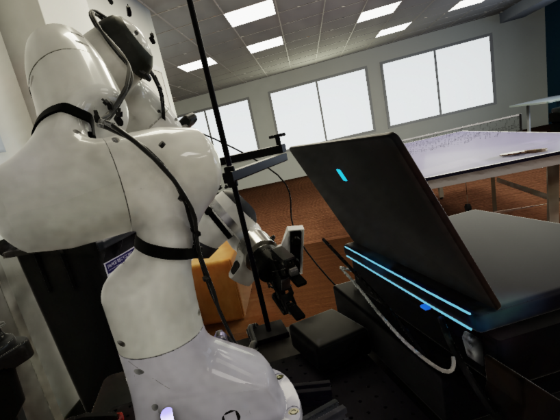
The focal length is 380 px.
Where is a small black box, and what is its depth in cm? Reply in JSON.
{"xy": [333, 351], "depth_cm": 62.3}
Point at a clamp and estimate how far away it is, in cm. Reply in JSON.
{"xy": [102, 419], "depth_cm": 61.7}
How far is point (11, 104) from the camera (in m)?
1.93
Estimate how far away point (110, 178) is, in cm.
38.7
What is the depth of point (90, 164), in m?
0.38
